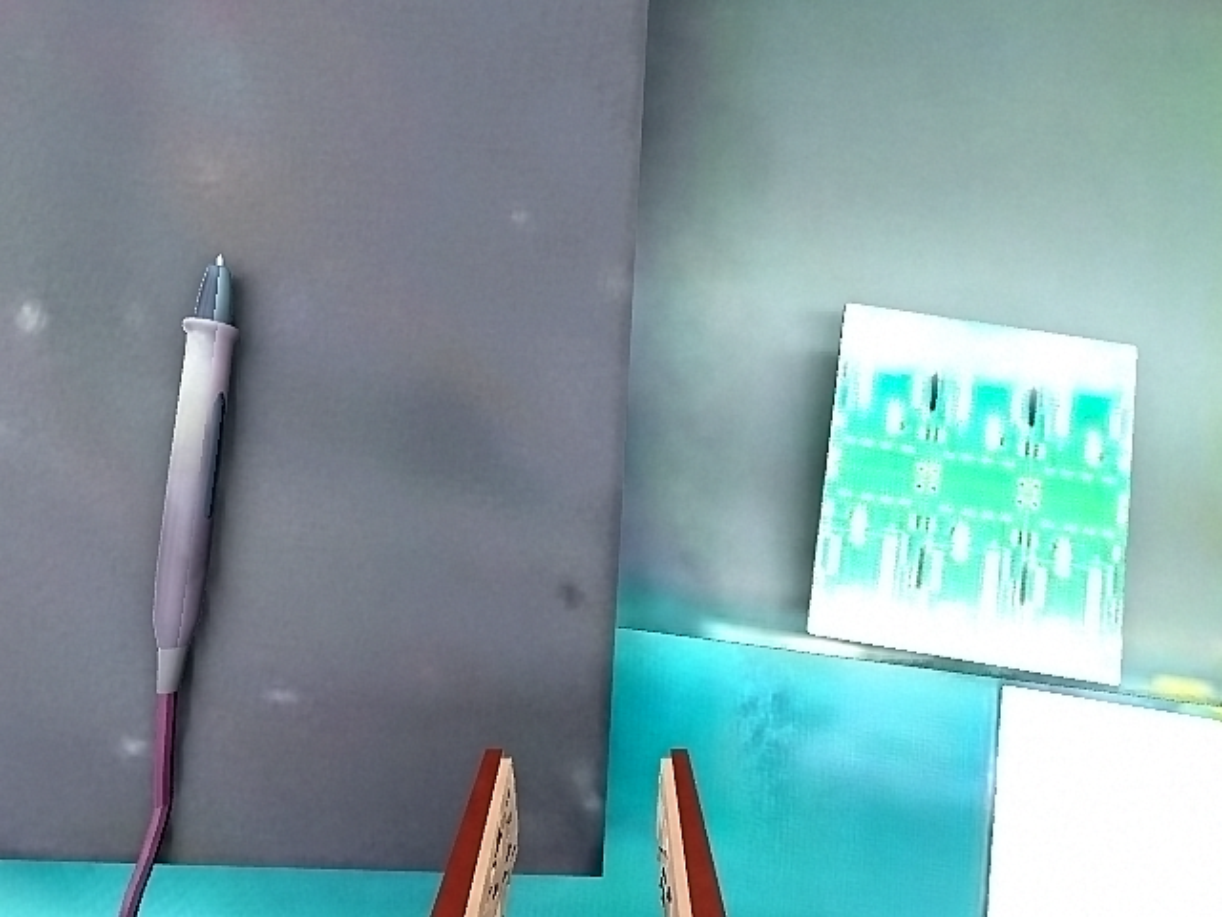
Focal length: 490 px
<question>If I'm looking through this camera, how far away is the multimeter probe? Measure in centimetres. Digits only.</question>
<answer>14.1</answer>
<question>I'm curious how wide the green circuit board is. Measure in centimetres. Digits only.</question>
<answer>13.1</answer>
